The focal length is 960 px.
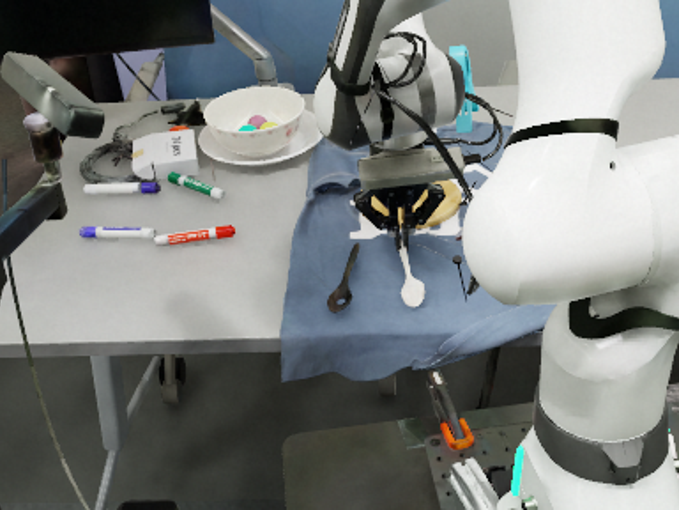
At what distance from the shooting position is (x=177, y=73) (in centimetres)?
230.0

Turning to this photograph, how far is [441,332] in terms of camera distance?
4.121ft

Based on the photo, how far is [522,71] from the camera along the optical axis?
2.415ft

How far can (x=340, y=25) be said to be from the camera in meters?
1.050

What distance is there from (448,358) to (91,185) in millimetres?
724

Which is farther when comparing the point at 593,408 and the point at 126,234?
the point at 126,234

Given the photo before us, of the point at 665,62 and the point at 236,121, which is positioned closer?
the point at 236,121

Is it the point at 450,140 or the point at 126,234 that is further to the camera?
the point at 126,234

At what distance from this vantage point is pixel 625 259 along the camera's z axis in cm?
70.7

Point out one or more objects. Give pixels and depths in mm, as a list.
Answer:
- dark plastic spoon [342, 285]: 1342 mm
- white bowl [218, 115]: 1732 mm
- coiled black cable [94, 179]: 1654 mm
- blue marker [117, 232]: 1499 mm
- white box [181, 156]: 1653 mm
- white plastic spoon [412, 296]: 1297 mm

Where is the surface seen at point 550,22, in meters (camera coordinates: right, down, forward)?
(0.155, -0.171, 0.700)

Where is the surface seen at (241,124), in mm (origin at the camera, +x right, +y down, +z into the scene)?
(-180, -238, 1759)

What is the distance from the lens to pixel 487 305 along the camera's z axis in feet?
4.247

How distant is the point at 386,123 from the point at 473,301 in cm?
31.0

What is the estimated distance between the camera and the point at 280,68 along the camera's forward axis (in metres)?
2.297

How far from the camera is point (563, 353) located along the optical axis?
0.803 m

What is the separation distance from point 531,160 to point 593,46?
0.092m

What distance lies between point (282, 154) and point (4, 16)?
1.741 feet
